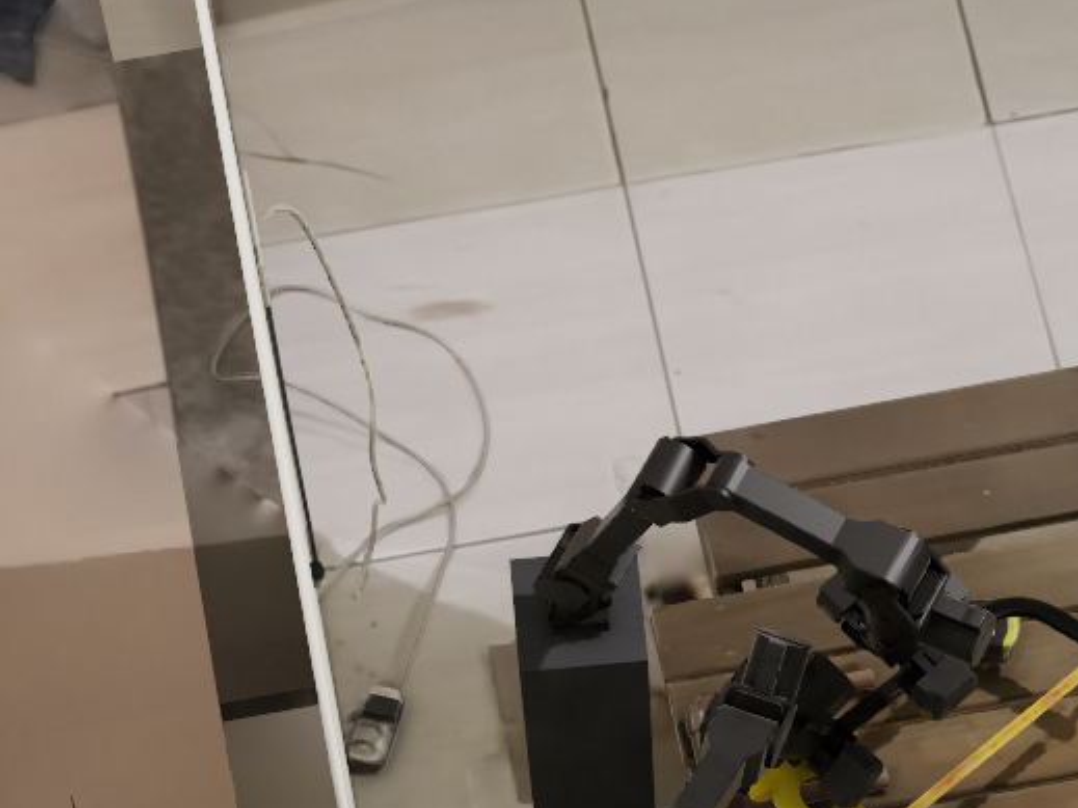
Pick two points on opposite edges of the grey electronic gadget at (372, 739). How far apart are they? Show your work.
True size: about 11.2 cm
Edges: (364, 768), (389, 687)
Apparent size = sqrt((389 - 364)^2 + (768 - 687)^2) = 85 px
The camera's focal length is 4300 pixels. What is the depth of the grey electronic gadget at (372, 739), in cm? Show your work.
Depth = focal length * true size / apparent size = 4300 * 11.2 / 85 = 566.6 cm
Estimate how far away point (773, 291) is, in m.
5.697
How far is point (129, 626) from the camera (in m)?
5.475
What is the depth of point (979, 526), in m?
5.035
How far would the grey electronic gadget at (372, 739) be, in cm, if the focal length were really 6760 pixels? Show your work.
Depth = focal length * true size / apparent size = 6760 * 11.2 / 85 = 890.7 cm
